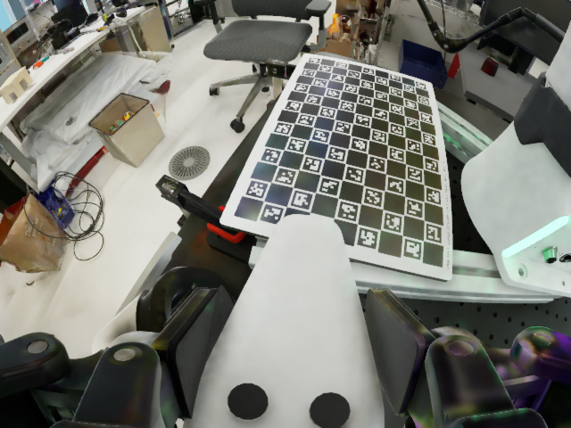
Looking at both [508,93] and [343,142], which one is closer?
[343,142]

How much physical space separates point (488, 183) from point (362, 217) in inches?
4.99

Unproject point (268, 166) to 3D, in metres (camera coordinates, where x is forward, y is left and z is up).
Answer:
(0.238, 0.015, 0.044)

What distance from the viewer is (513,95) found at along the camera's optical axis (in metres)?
0.654

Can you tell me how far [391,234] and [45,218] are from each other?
4.684ft

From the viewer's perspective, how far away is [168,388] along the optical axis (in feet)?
0.138

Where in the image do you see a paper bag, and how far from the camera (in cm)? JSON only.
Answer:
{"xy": [15, 247], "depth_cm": 68.8}

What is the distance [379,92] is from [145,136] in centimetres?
131.6

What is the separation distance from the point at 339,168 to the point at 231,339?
0.652ft

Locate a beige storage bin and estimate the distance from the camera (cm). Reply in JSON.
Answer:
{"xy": [123, 137], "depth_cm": 111.7}

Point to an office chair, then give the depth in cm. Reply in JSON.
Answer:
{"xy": [274, 40], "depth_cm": 109.7}

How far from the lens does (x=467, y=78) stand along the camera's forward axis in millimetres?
670

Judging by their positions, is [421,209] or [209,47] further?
[209,47]

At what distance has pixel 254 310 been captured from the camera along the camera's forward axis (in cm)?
7.1

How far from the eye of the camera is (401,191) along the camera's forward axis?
224 mm

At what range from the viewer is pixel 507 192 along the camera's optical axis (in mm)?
167

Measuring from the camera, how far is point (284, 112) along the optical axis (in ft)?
0.904

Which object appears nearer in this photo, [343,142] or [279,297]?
[279,297]

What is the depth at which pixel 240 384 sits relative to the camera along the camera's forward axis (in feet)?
0.163

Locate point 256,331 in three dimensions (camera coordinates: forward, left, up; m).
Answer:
(0.065, 0.008, -0.031)
